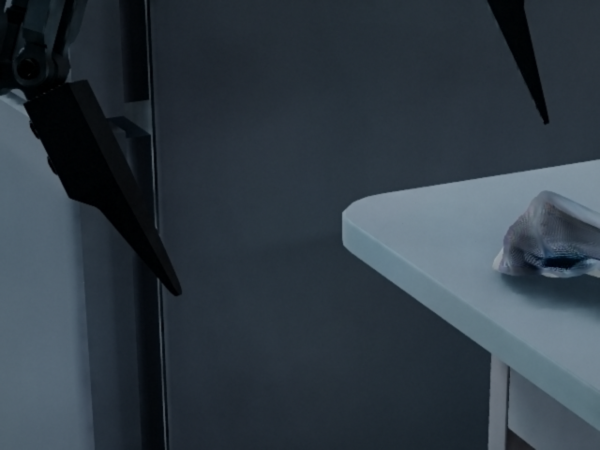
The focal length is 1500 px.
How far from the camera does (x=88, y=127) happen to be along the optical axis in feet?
1.200

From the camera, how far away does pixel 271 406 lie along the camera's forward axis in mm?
1008

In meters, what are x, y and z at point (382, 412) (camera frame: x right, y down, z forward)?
(0.058, 0.132, 1.053)

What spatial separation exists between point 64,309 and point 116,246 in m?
0.059

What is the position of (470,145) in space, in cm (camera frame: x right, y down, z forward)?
(11.6, -5.4, 101.7)

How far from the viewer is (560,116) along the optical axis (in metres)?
1.045

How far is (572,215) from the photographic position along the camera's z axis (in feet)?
1.648

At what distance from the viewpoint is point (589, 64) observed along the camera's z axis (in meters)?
1.042

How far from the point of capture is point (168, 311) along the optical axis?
0.949 m

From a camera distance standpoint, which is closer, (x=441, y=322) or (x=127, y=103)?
(x=127, y=103)

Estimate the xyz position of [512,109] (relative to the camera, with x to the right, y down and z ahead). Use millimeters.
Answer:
(145, -79, 1024)

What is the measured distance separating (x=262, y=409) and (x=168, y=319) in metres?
0.103

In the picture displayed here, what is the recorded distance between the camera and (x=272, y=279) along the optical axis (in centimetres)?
97.7

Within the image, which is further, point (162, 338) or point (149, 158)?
point (162, 338)

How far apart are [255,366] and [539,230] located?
0.521 meters

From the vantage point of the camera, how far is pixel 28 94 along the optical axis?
37.1cm

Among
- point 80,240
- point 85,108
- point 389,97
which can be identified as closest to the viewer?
point 85,108

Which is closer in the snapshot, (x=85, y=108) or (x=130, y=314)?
(x=85, y=108)

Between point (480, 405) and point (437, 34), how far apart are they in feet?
0.932

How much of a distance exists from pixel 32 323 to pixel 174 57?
220 millimetres

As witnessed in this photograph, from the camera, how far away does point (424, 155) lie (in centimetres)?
100.2

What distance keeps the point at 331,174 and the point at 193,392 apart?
0.168 meters

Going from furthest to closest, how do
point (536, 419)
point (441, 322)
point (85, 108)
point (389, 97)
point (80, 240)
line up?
point (441, 322) > point (389, 97) > point (80, 240) > point (536, 419) > point (85, 108)
